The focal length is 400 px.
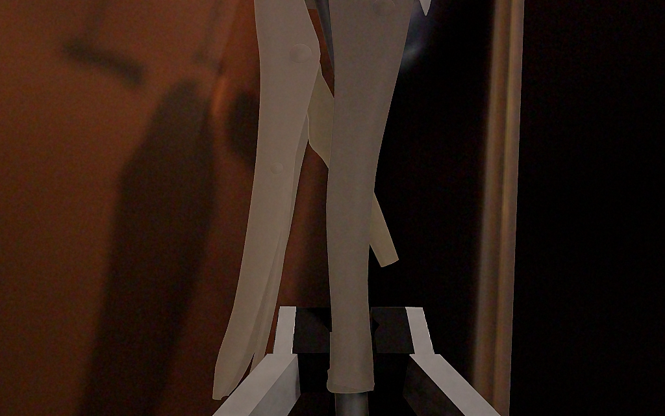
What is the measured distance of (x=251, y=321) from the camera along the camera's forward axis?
0.10 meters

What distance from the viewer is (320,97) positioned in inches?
5.12

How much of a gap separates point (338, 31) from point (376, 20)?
1.3 cm

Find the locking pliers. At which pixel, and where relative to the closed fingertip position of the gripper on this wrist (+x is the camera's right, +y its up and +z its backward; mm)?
[288, 88], offset (-19, 71, -6)

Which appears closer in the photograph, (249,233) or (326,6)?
(249,233)

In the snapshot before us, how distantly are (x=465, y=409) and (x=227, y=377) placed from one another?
0.06 m

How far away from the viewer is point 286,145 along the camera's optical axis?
0.12m

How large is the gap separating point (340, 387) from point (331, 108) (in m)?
0.08

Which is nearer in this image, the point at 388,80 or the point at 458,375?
the point at 458,375

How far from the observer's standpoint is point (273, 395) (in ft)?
0.31

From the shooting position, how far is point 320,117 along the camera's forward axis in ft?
0.42

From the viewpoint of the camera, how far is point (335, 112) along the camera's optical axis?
122 mm

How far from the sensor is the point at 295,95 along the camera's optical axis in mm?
125

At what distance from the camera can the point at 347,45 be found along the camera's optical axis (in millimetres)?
129

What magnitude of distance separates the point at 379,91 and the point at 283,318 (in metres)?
0.07

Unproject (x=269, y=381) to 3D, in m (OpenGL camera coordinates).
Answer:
(-0.015, -0.040, -0.093)

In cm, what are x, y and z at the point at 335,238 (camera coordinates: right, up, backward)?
(0.1, -0.8, -11.1)
